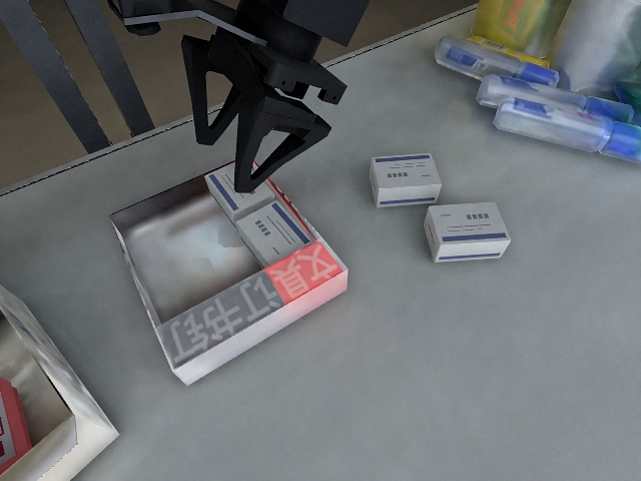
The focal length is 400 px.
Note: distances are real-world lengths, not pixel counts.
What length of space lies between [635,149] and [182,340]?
0.409 metres

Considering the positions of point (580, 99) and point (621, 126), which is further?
point (580, 99)

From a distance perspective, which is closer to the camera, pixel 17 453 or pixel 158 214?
pixel 17 453

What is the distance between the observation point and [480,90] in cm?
41.3

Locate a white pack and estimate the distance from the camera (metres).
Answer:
(263,242), 0.298 metres

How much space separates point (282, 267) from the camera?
0.280 m

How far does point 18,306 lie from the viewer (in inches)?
10.98

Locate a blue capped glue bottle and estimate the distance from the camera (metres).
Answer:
(619, 140), 0.357 metres

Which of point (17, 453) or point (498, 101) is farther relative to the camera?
point (498, 101)

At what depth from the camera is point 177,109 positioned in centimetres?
192.1

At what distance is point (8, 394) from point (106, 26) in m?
0.643

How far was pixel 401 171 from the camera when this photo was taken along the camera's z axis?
34.1cm

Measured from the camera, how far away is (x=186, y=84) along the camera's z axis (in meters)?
2.043

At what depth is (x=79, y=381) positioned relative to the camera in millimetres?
263

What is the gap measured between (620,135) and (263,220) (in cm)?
32.6

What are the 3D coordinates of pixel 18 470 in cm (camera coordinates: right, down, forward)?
(-14.3, 10.9, 18.9)

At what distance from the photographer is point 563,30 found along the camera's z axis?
0.408 metres

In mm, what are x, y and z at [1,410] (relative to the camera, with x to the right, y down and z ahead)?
(-186, 99, 232)

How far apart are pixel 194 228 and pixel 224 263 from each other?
0.046 m
